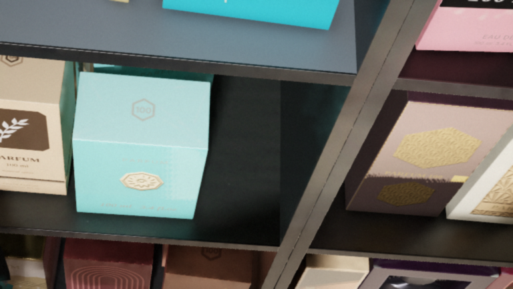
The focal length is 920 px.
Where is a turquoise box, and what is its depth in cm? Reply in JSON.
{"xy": [138, 138], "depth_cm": 66.6}
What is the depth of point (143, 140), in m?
0.666
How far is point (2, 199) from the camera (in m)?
0.769
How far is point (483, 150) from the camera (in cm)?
70.1
